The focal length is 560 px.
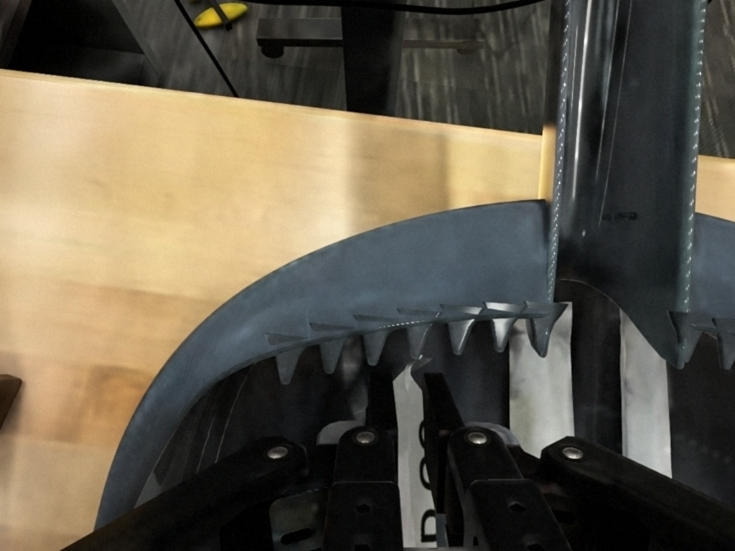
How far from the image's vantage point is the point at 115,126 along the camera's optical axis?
0.209m

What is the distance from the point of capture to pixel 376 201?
20.2 cm

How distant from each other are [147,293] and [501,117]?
1.269 meters

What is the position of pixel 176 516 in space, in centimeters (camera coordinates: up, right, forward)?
(-3.9, -3.1, 9.1)

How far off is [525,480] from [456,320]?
0.032 metres

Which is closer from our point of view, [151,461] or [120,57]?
[151,461]

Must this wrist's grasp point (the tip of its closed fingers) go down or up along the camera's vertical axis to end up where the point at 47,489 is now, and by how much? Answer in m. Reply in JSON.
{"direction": "down", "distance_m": 0.031}

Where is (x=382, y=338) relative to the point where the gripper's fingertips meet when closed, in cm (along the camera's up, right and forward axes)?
(2.5, -0.8, -5.2)

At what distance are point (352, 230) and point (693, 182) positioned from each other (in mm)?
112

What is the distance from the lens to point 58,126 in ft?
0.686

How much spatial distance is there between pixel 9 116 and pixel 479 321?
7.44 inches

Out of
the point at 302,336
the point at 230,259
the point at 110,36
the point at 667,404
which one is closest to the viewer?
the point at 302,336

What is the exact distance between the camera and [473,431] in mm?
121

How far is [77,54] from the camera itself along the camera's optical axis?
1.286 metres

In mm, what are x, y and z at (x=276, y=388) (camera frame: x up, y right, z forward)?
(-37, -30, 182)

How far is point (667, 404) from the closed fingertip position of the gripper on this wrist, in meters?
0.079

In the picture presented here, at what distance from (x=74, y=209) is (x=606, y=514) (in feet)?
0.627

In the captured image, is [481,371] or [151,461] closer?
[151,461]

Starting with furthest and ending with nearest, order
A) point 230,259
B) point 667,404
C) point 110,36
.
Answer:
point 110,36 → point 230,259 → point 667,404

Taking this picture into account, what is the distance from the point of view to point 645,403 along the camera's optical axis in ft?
0.548

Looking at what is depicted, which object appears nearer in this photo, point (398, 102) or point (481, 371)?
point (481, 371)

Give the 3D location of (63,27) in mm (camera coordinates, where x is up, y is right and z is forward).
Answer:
(547, -670, 1232)

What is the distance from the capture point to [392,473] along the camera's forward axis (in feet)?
0.347

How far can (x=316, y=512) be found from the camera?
4.41 inches

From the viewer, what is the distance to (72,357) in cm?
18.7

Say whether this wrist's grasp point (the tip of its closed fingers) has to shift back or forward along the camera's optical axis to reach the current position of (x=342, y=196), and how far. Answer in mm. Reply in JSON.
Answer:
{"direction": "forward", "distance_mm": 38}
